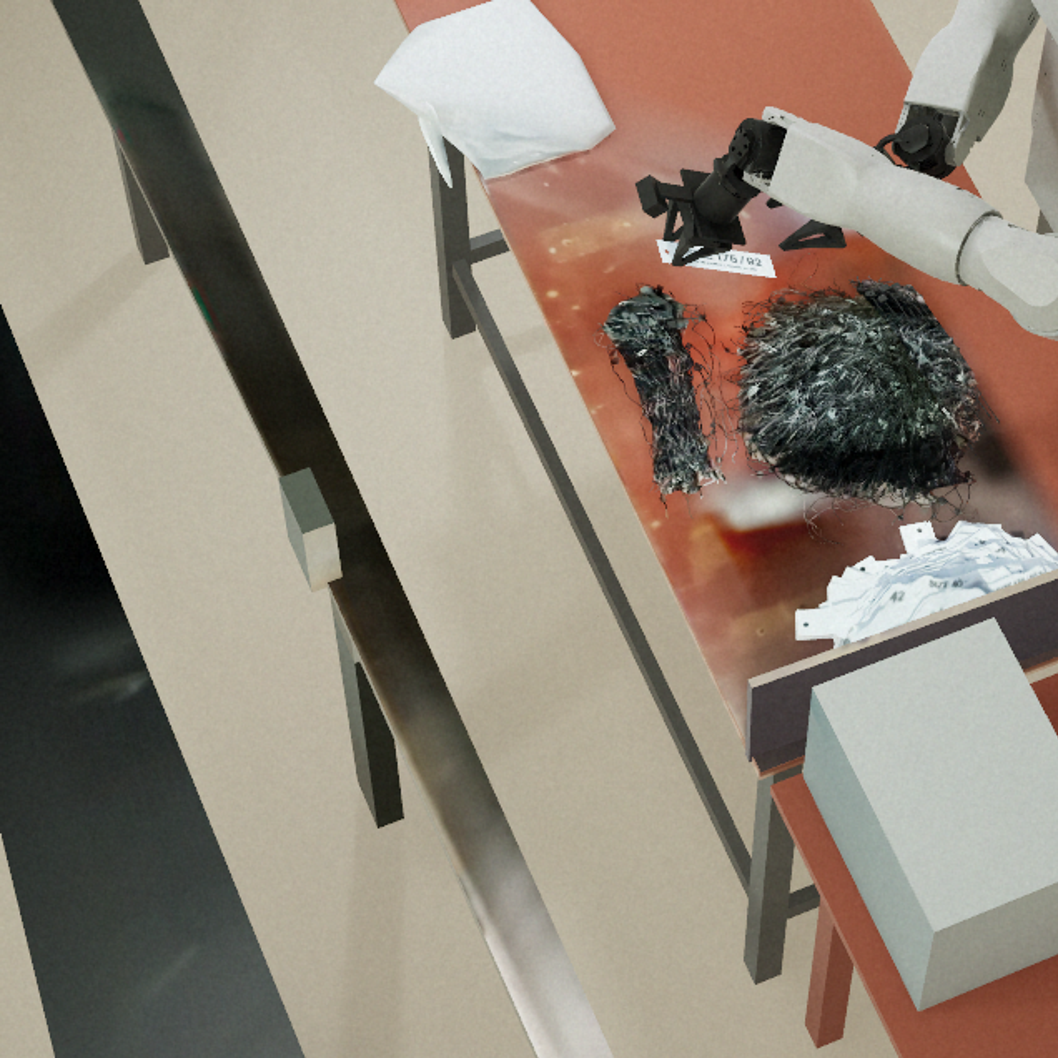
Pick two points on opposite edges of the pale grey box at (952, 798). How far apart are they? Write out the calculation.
Real size ≈ 39.9 cm
Endpoints: (885, 660), (1034, 964)
Apparent size = √((1034 - 885)² + (964 - 660)²) = 339 px
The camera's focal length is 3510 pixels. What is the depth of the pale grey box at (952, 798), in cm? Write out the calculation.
Distance from the camera = focal length × real size / apparent size = 3510 × 39.9 / 339 = 413.1 cm
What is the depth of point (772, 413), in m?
4.411
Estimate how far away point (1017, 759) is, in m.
3.953
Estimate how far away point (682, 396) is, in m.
4.428
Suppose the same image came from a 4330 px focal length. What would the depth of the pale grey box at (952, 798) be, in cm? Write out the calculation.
Distance from the camera = focal length × real size / apparent size = 4330 × 39.9 / 339 = 509.6 cm
